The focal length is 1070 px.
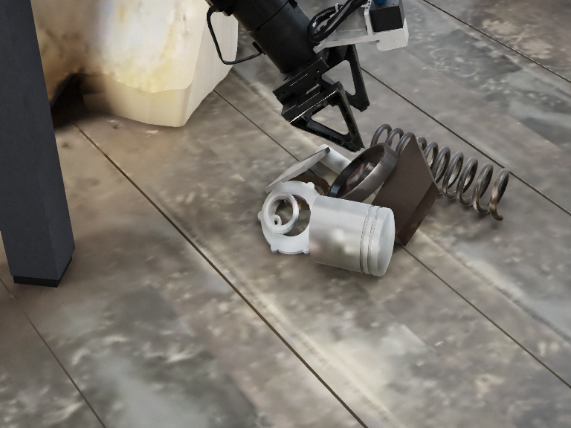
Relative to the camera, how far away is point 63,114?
4.297 ft

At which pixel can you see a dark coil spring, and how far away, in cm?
(504,172), 112.4 cm

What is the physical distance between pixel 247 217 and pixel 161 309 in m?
0.167

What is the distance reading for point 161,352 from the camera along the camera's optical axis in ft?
3.267

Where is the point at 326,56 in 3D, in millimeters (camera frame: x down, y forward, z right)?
(-157, 1067, 41)

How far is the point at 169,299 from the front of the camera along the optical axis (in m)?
1.055

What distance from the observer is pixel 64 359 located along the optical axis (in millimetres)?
991

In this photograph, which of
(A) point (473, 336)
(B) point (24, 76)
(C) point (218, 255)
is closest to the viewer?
(B) point (24, 76)

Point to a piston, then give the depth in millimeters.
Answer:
(330, 238), 1049 millimeters

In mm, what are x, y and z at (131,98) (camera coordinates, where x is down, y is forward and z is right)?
(-140, 1296, -186)

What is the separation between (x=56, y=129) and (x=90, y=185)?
0.438 feet

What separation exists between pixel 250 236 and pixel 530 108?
1.389 feet

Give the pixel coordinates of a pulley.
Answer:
(355,185)

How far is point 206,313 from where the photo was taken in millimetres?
1038

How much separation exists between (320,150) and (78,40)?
12.72 inches

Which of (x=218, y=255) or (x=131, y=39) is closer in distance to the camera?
(x=218, y=255)

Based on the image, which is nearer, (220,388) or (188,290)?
(220,388)

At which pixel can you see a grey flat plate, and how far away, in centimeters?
(291, 172), 119.7 centimeters

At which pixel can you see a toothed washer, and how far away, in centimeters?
[272,202], 115.1 centimeters

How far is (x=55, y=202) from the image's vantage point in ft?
3.400

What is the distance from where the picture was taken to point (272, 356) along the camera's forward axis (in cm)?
98.9

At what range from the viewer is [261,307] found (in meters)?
1.043
